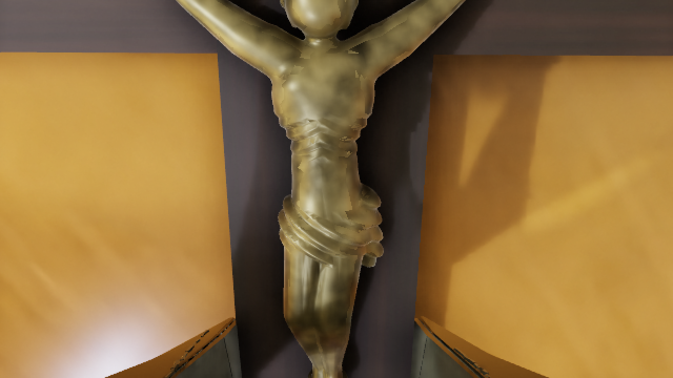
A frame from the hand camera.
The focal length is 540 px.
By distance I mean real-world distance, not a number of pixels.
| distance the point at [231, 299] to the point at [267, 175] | 5.0 centimetres |
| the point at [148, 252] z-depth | 13.3 centimetres |
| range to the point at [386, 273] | 10.8 centimetres |
